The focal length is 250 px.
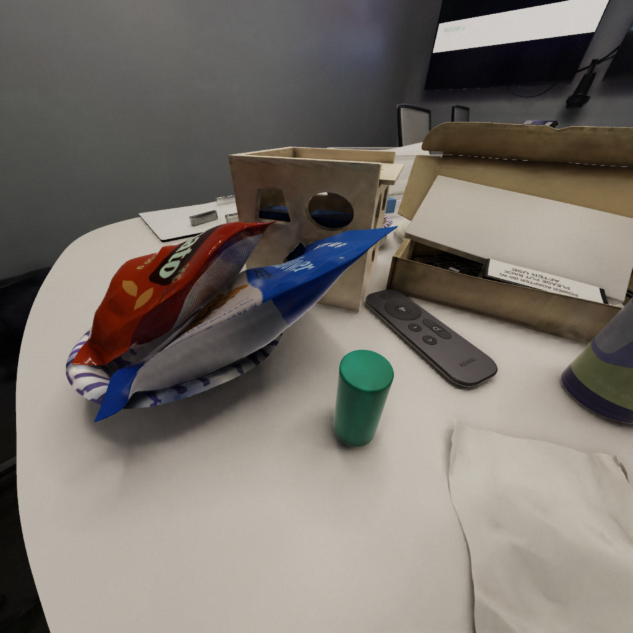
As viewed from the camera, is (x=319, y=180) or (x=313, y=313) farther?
(x=313, y=313)

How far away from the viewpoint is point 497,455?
155 mm

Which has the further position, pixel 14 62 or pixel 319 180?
pixel 14 62

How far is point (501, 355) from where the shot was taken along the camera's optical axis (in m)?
0.230

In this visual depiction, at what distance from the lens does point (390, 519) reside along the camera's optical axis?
132mm

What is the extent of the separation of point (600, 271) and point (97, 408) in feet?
1.606

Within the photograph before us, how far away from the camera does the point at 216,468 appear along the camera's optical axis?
15.0 centimetres

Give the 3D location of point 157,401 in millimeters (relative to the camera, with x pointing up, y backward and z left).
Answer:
(-47, -137, 88)

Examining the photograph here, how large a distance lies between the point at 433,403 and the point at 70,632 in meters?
0.217

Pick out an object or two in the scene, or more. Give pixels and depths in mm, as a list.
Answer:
- dark grey remote (454, 366): 208 mm
- red snack bag (183, 269): 152 mm
- green block (355, 416): 140 mm

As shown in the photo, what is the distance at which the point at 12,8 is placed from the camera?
3.021 feet

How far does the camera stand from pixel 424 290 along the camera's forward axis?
0.952 feet

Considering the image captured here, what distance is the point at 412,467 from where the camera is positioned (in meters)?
0.153

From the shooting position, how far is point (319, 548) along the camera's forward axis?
0.123m

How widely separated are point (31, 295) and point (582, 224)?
5.886 feet

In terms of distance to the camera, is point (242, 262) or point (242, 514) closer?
point (242, 514)

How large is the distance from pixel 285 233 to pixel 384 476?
220 mm

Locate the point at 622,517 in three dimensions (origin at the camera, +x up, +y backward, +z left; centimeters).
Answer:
(-10.7, -13.1, -16.2)
